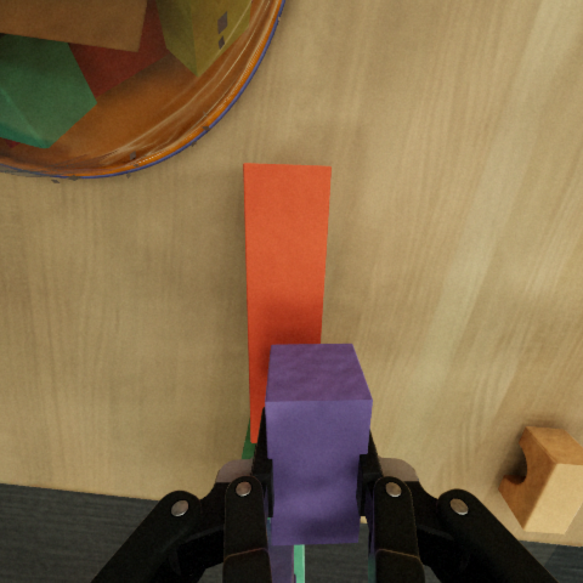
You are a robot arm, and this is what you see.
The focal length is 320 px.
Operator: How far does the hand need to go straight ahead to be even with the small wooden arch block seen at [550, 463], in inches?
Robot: approx. 2.5 in
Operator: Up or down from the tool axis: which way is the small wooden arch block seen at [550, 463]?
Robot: down
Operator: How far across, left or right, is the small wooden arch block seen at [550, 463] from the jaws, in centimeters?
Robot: 18.3 cm to the right
